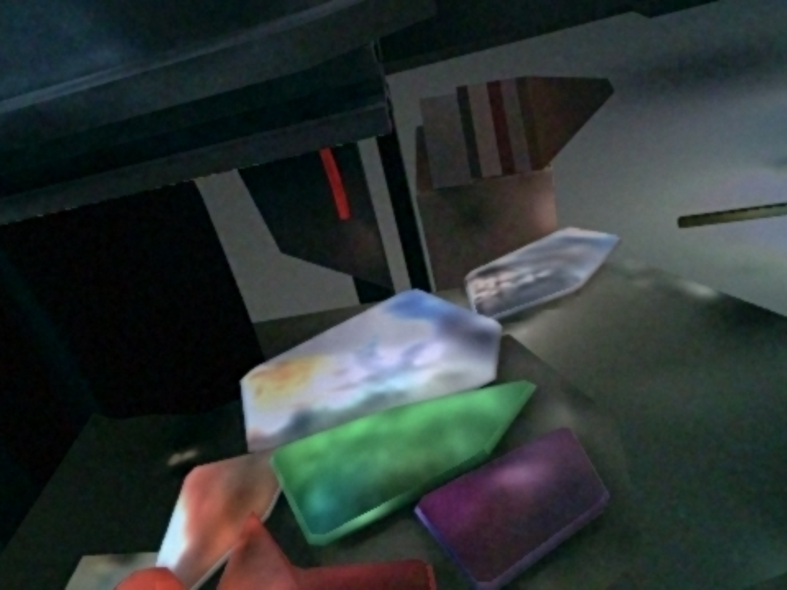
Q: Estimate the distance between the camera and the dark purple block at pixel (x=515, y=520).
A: 19.1 centimetres
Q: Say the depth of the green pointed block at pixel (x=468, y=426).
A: 23.1 centimetres
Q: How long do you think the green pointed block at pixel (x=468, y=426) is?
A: 10.8 centimetres
